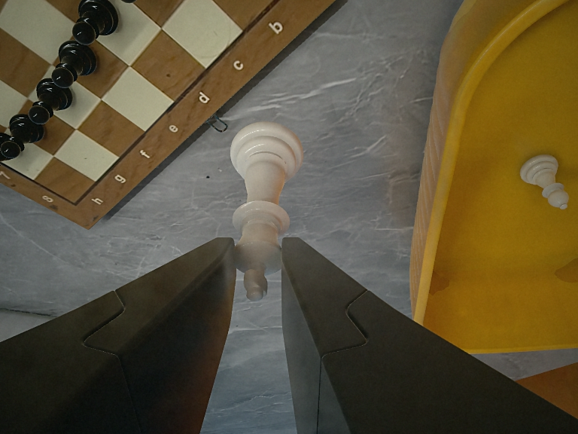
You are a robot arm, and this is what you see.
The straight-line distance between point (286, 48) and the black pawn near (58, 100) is 113 mm.
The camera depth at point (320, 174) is 264 mm.
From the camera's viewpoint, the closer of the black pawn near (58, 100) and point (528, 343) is the black pawn near (58, 100).
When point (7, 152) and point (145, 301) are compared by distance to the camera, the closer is point (145, 301).
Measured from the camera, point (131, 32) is 188 mm away.
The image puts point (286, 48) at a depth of 208 mm.
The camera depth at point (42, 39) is 190 mm.
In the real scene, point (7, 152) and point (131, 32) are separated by 85 mm, point to point.
